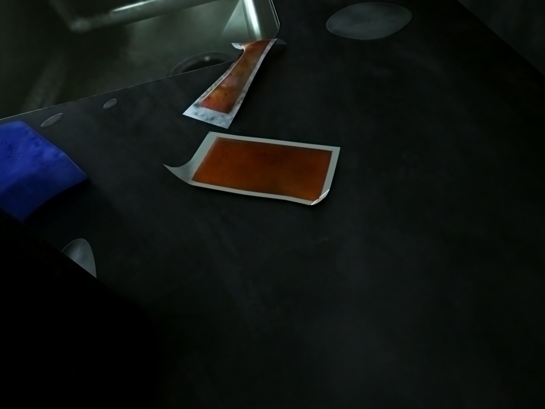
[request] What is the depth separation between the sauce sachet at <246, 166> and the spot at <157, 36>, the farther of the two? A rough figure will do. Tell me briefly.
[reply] 44cm, approximately.
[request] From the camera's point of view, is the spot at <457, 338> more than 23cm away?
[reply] no
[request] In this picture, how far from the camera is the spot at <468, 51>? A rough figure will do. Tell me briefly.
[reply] 19cm.
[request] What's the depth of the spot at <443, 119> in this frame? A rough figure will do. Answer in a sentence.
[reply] The depth is 17cm.
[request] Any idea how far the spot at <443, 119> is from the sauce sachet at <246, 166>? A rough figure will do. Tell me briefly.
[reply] 10cm
